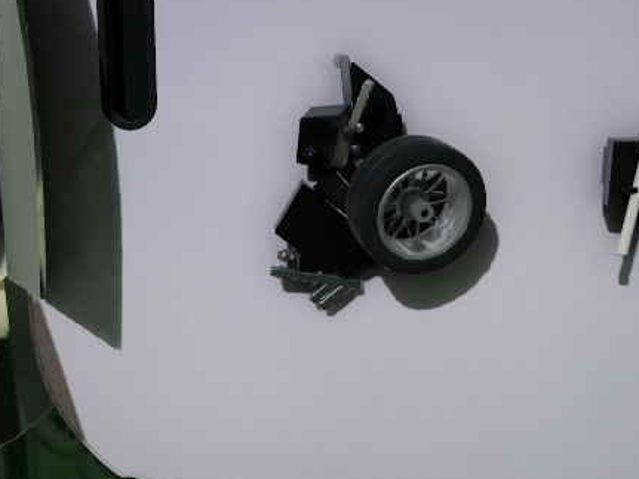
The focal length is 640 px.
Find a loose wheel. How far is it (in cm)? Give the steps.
Location: (461, 211)
Endpoints: (367, 251), (464, 154)
Apparent size = √((464 − 367)² + (251 − 154)²) = 137 px
Actual size ≈ 4.8 cm
Distance from the camera = focal length × actual size ÷ apparent size = 640 × 4.8 ÷ 137 = 22.4 cm
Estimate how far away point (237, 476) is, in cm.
27.7
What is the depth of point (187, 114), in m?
0.253
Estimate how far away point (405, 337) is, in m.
0.265
